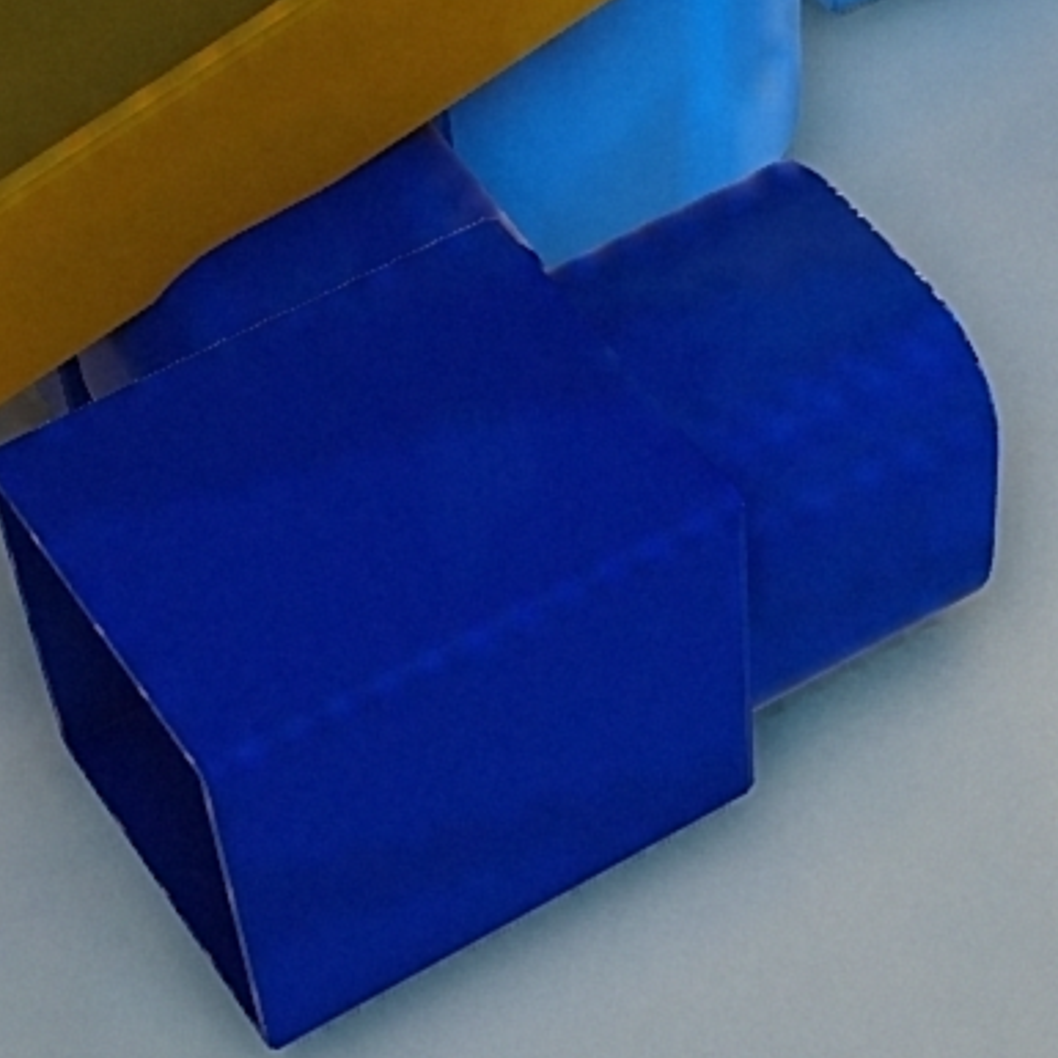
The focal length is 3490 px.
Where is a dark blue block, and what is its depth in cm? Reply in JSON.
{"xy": [487, 649], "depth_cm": 20.8}
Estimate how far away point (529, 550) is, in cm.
21.1
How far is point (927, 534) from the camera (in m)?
0.23
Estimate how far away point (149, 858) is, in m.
0.23
